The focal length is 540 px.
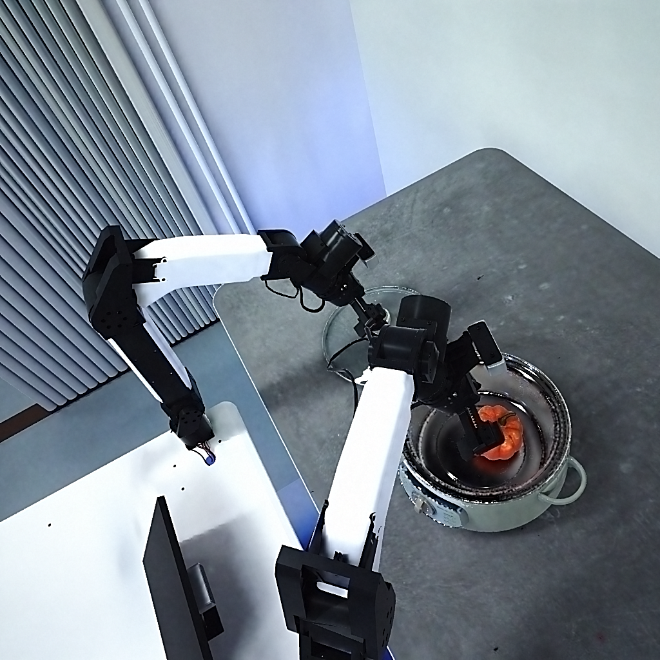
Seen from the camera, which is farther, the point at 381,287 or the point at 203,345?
the point at 203,345

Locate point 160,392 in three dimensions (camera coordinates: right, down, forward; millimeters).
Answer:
(-268, 99, 863)

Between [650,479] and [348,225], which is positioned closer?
[650,479]

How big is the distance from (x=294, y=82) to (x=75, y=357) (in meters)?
1.233

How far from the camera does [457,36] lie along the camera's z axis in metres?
1.229

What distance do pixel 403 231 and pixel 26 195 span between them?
3.603 feet

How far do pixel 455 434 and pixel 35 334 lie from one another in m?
1.567

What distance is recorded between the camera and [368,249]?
0.874 metres

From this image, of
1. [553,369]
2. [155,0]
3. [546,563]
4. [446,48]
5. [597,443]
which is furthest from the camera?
[155,0]

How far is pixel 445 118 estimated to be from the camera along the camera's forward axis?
1.467 metres

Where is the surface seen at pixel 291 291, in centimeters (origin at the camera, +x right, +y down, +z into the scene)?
(-8.3, -8.3, 118.2)

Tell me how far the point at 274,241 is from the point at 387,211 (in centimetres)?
53.7

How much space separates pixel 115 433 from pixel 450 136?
153.6 cm

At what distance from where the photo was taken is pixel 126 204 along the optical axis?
170.0 cm

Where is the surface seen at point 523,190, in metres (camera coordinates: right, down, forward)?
(0.427, -0.307, 1.199)

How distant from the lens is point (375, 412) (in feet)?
1.671

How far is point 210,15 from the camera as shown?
147.9 centimetres

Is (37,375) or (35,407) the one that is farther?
(35,407)

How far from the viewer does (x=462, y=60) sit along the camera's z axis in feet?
4.139

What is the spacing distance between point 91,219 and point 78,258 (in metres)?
0.143

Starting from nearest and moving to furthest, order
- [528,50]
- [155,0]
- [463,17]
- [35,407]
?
[528,50]
[463,17]
[155,0]
[35,407]

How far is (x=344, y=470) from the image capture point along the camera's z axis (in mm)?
480

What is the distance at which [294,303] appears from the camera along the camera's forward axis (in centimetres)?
115.9
